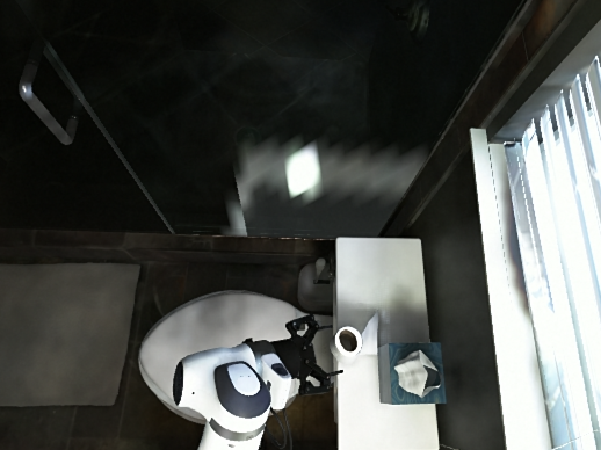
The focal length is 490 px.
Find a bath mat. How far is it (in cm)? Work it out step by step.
Location: (77, 349)
Edge pixels: (37, 263), (37, 405)
Size in the image = 405 − 263 = 142 px
True size ≈ 49.0 cm
Depth = focal length × true size ÷ size in the image = 490 × 49.0 ÷ 142 = 169.1 cm
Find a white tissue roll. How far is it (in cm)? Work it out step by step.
Location: (354, 338)
Edge pixels: (332, 354), (376, 332)
Size in the image = √((376 − 332)² + (354 − 332)²) = 49 px
True size ≈ 11.3 cm
Depth = focal length × true size ÷ size in the image = 490 × 11.3 ÷ 49 = 113.0 cm
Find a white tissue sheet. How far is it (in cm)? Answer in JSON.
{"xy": [417, 375], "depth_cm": 91.5}
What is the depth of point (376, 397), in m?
1.068
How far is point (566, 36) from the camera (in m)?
0.662
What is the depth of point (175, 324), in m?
1.426
